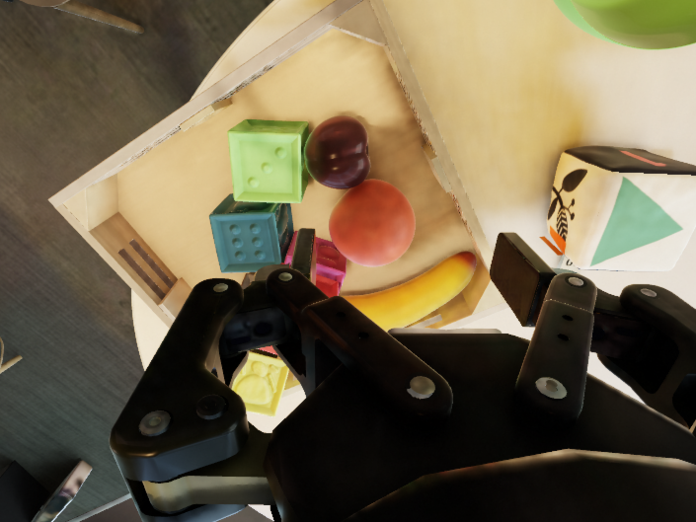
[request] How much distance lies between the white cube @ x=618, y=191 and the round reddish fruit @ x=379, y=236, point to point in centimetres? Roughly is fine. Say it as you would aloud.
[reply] Seventeen centimetres
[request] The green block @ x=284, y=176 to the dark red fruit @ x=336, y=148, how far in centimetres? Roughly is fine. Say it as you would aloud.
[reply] Four centimetres
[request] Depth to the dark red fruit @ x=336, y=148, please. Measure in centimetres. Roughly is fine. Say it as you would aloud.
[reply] Thirty centimetres
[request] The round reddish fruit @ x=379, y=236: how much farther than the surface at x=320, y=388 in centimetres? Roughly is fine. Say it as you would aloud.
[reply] Twenty-two centimetres
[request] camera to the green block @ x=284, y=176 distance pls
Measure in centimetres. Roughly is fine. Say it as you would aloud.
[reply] Thirty centimetres
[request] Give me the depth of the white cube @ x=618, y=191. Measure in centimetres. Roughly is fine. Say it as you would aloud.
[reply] Twenty-eight centimetres
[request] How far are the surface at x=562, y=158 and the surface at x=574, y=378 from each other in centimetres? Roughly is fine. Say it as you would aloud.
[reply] Thirty-one centimetres
